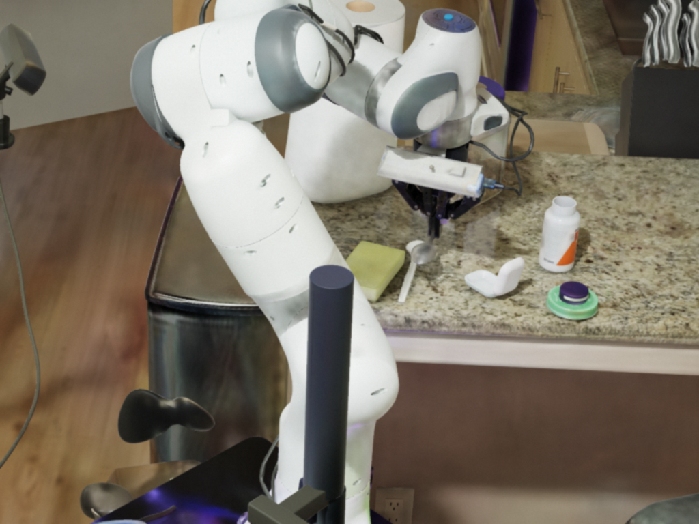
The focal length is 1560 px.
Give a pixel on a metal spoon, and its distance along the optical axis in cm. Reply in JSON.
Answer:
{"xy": [427, 250], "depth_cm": 214.6}

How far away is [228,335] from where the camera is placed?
106.36 inches

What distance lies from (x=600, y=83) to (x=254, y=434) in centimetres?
96.8

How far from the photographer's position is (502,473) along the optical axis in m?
2.873

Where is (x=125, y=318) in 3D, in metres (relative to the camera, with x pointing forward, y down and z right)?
(3.813, 0.139, -0.545)

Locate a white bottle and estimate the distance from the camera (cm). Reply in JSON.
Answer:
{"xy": [558, 221], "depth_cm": 219.4}

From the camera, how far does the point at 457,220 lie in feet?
7.718

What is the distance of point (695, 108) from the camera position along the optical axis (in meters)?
2.622

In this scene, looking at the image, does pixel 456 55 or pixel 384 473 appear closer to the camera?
pixel 456 55

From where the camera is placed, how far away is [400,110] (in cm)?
192.1

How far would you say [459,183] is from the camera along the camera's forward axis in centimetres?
200.8

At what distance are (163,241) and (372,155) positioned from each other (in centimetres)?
62.3

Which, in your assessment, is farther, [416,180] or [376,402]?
[416,180]

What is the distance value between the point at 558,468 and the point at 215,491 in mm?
922

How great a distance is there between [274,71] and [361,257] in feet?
2.260

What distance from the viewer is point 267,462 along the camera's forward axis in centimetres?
220.2

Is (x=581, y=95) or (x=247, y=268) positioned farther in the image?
(x=581, y=95)

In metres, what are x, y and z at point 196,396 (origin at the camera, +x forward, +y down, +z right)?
(2.775, 0.238, -0.271)

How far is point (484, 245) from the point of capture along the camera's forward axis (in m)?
2.293
